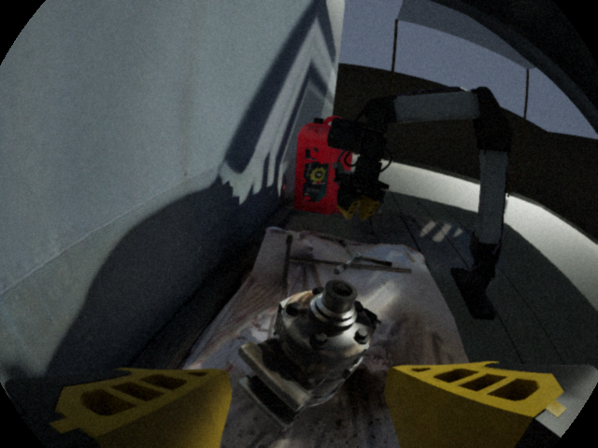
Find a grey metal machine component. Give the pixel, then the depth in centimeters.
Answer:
(325, 319), 19.0 centimeters

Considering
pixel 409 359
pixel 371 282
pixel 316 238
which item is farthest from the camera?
pixel 316 238

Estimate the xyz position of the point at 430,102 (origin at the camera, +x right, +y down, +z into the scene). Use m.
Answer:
(0.259, -0.240, 0.366)

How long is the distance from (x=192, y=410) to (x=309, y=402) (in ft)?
0.753

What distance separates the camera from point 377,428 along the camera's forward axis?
7.57 inches

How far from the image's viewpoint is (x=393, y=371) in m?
0.065

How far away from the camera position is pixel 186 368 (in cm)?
25.0

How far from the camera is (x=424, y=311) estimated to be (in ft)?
1.317

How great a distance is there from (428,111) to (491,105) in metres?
0.135

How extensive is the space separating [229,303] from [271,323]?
8.2cm

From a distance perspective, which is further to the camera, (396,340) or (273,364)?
(396,340)

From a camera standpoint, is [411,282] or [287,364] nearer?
[287,364]

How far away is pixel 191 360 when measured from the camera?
0.263 m

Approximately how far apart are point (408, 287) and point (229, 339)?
0.383 m

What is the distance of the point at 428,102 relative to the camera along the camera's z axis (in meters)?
0.367

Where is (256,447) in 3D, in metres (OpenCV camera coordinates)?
(-0.047, 0.246, 0.169)

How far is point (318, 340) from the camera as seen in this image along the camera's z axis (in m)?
0.175

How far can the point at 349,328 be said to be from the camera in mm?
196
